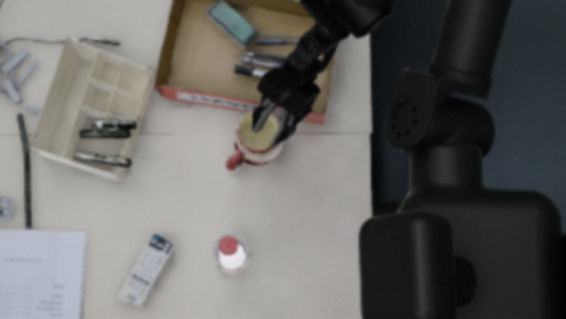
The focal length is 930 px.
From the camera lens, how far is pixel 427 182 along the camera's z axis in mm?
1270

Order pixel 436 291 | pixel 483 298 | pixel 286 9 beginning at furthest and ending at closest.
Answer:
1. pixel 286 9
2. pixel 483 298
3. pixel 436 291

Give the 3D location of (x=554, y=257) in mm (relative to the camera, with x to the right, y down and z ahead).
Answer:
(355, 128, 1223)

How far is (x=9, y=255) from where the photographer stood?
5.796ft

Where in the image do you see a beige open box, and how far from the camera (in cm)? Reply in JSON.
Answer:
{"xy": [63, 115], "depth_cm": 183.2}

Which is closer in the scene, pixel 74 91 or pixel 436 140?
pixel 436 140

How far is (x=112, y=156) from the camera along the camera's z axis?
1739 millimetres

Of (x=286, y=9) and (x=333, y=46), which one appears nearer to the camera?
(x=333, y=46)

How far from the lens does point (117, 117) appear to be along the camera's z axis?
69.53 inches

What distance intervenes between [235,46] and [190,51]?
9.2 cm

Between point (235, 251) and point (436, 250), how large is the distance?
20.52 inches

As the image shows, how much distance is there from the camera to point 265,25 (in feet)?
6.164

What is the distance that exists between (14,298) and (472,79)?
97.8cm

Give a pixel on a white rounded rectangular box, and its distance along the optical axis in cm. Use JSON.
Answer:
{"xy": [133, 290], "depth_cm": 174.5}

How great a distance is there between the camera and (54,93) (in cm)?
175.6

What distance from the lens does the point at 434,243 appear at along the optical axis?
1126mm

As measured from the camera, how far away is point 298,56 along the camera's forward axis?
152.0 cm

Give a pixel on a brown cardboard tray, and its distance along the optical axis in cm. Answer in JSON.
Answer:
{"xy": [192, 56], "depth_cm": 186.2}

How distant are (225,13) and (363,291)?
2.789ft

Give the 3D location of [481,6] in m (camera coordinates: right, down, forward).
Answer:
(0.267, -0.206, 1.261)
